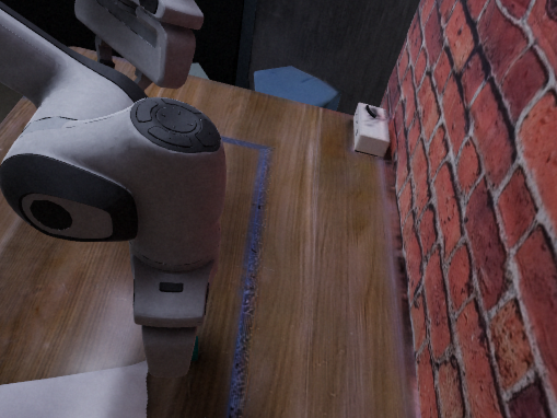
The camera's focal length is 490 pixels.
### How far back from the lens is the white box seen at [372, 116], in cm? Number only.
117

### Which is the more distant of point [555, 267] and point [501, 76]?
point [501, 76]

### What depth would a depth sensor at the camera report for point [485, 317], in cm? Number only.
55

